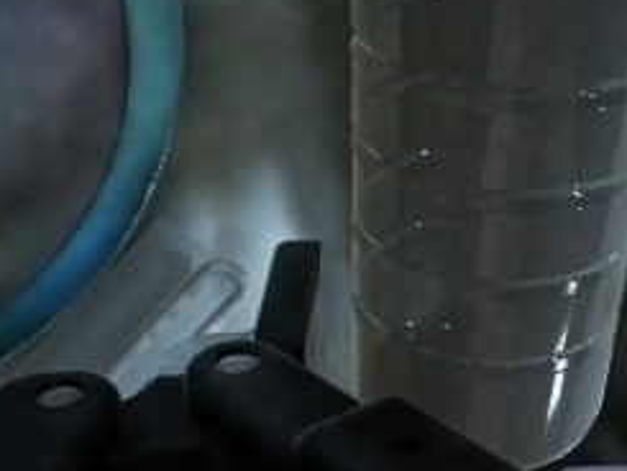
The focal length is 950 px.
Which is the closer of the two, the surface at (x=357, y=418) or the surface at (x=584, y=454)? the surface at (x=357, y=418)
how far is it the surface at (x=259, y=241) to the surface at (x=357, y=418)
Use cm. about 16 centimetres
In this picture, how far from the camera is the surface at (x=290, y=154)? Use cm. about 24 centimetres
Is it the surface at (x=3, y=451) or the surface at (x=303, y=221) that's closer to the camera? the surface at (x=3, y=451)
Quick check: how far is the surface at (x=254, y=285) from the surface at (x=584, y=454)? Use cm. about 14 centimetres
